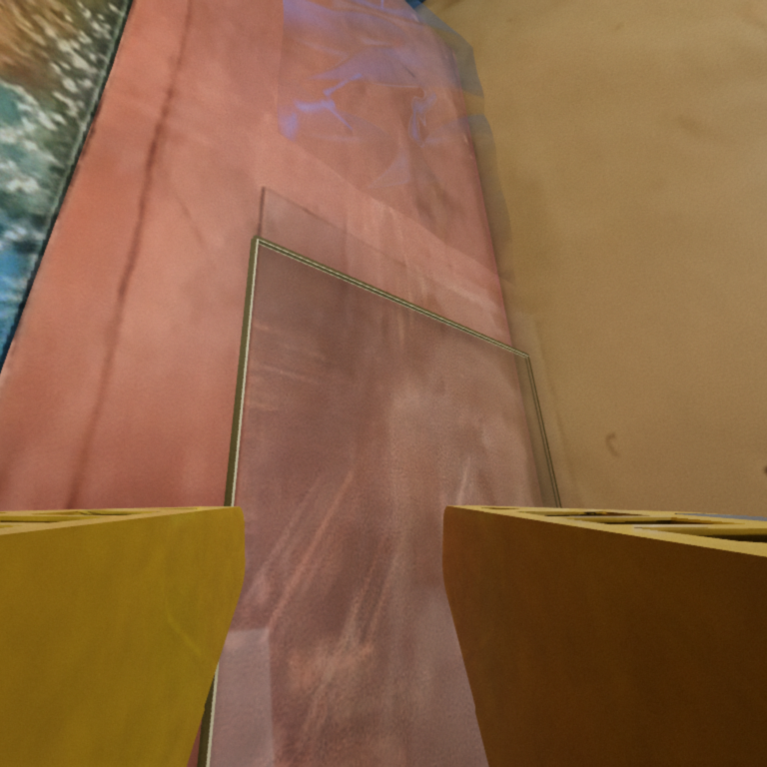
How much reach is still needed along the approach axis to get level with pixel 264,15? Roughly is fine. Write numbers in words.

Eighteen centimetres

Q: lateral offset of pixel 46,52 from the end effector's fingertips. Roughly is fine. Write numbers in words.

Left ten centimetres

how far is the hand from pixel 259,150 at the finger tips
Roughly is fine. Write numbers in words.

Eighteen centimetres

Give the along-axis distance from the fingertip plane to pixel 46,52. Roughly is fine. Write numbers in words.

Eight centimetres

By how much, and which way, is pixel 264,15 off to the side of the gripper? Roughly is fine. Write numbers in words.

Left five centimetres

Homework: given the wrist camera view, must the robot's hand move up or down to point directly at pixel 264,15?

Up

